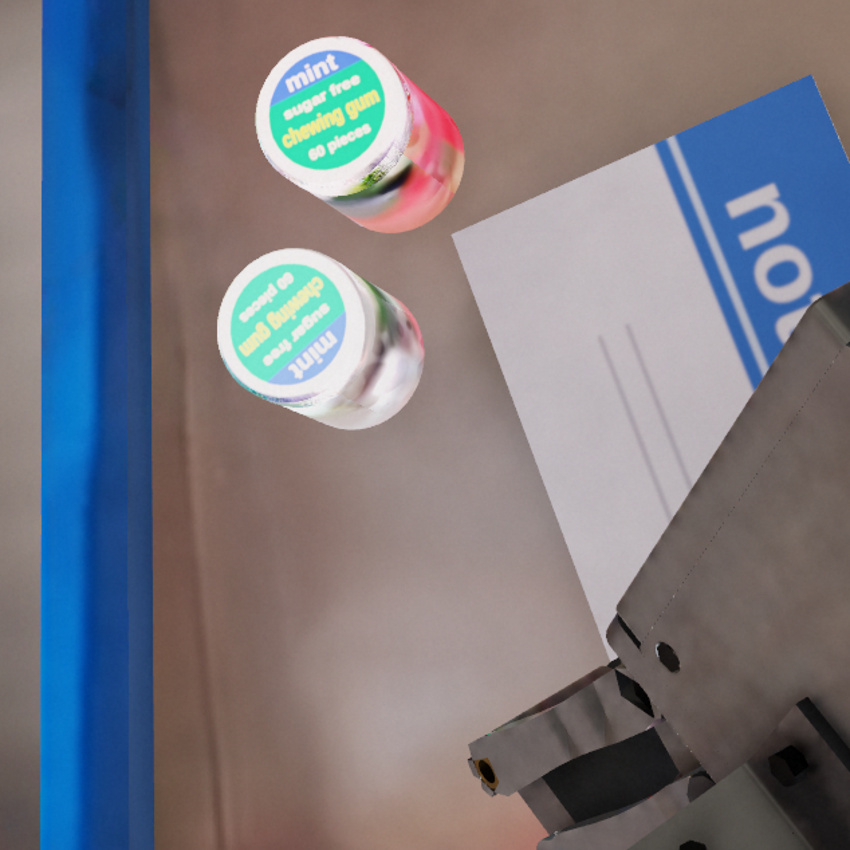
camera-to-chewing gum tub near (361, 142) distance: 0.821 m
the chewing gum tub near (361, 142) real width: 0.050 m
